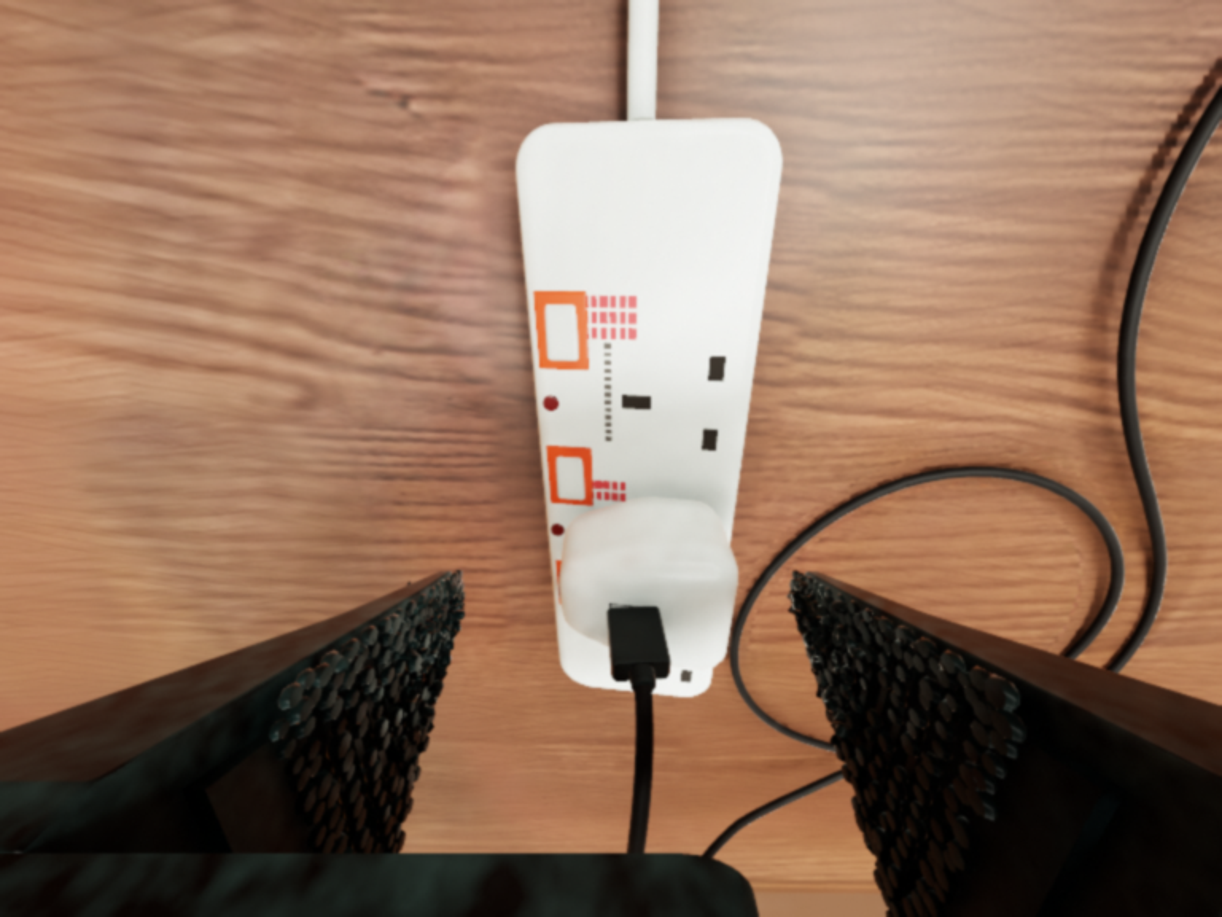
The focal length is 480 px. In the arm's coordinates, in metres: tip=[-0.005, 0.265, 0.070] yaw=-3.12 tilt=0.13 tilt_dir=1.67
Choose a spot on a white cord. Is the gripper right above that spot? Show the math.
White cord: at (643, 13)
Going straight down, the gripper lands at: (622, 491)
Gap right in the image: about 0.004 m
Gap up in the image: about 0.121 m
Image right, in the arm's axes = (cos(yaw), sin(yaw)) = (cos(-3.12), sin(-3.12)) = (-1.000, -0.022)
Image up, in the arm's axes = (-sin(yaw), cos(yaw)) = (0.022, -1.000)
Move = gap right * image right + gap up * image up = 0.004 * (-1.000, -0.022) + 0.121 * (0.022, -1.000) = (-0.001, -0.121) m
Target = tip + move = (-0.005, 0.265) + (-0.001, -0.121) = (-0.006, 0.144) m
Length of the move = sqrt((-0.001)^2 + (-0.121)^2) = 0.121 m
Lined up (within 0.02 m)? 0.121 >= 0.02, so no
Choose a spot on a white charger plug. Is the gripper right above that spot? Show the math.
White charger plug: at (697, 594)
Going straight down, the gripper lands at: (622, 491)
Gap right in the image: about 0.019 m
Gap up in the image: about -0.008 m
Image right, in the arm's axes = (cos(yaw), sin(yaw)) = (cos(-3.12), sin(-3.12)) = (-1.000, -0.022)
Image up, in the arm's axes = (-sin(yaw), cos(yaw)) = (0.022, -1.000)
Move = gap right * image right + gap up * image up = 0.019 * (-1.000, -0.022) + (-0.008) * (0.022, -1.000) = (-0.019, 0.008) m
Target = tip + move = (-0.005, 0.265) + (-0.019, 0.008) = (-0.024, 0.273) m
Length of the move = sqrt((-0.019)^2 + 0.008^2) = 0.021 m
Lined up (within 0.02 m)? 0.021 >= 0.02, so no
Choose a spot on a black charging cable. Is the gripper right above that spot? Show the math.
Black charging cable: at (1159, 577)
Going straight down, the gripper lands at: (622, 491)
Gap right in the image: about 0.234 m
Gap up in the image: about -0.061 m
Image right, in the arm's axes = (cos(yaw), sin(yaw)) = (cos(-3.12), sin(-3.12)) = (-1.000, -0.022)
Image up, in the arm's axes = (-sin(yaw), cos(yaw)) = (0.022, -1.000)
Move = gap right * image right + gap up * image up = 0.234 * (-1.000, -0.022) + (-0.061) * (0.022, -1.000) = (-0.235, 0.056) m
Target = tip + move = (-0.005, 0.265) + (-0.235, 0.056) = (-0.240, 0.321) m
Length of the move = sqrt((-0.235)^2 + 0.056^2) = 0.242 m
Lined up (within 0.02 m)? 0.242 >= 0.02, so no
